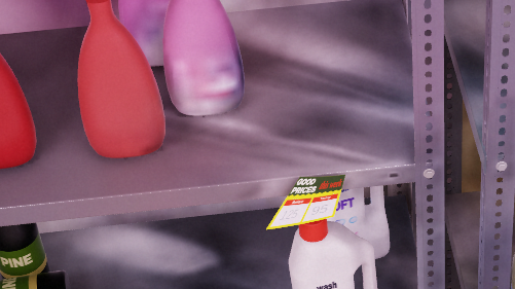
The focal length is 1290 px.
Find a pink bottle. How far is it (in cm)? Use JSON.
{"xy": [194, 79], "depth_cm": 160.6}
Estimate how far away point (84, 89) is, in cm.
152.4
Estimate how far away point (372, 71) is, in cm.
171.5
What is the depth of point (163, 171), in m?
1.576
